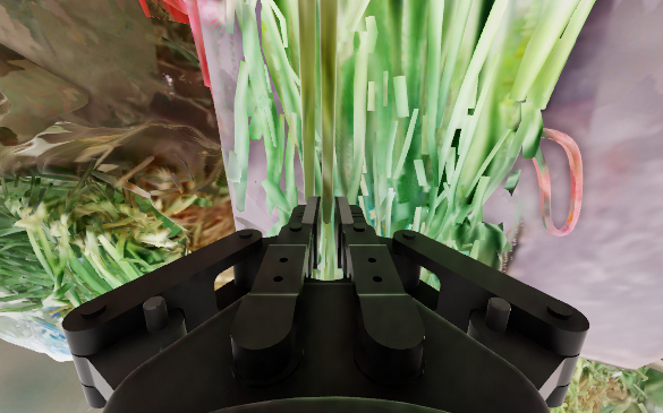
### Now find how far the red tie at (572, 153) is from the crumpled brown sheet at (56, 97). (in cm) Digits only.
72.2

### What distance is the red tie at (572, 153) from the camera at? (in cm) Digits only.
16.5

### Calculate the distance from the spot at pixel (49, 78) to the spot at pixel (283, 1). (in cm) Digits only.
63.3

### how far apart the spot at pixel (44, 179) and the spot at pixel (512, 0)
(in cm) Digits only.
61.7

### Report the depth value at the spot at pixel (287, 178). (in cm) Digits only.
21.3

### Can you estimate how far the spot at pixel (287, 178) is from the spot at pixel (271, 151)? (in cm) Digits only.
2.5

